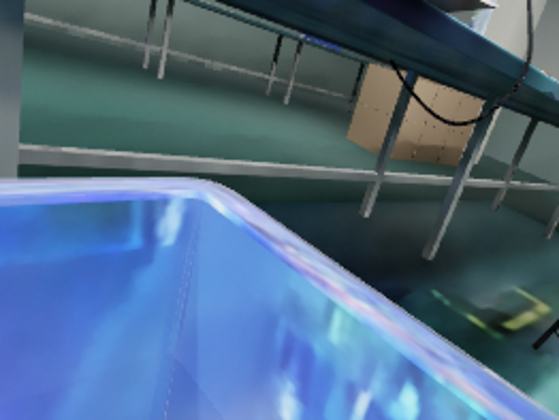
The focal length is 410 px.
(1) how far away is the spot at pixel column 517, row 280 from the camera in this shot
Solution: about 5.5 ft
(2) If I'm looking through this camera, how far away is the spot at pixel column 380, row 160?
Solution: about 6.2 ft
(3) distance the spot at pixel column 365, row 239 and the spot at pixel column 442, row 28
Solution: about 4.4 ft
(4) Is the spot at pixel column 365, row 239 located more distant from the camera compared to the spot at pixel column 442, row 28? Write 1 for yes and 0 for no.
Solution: 1
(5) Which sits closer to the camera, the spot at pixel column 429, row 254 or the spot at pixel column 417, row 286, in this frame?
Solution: the spot at pixel column 417, row 286
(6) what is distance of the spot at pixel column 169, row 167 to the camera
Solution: about 4.5 ft
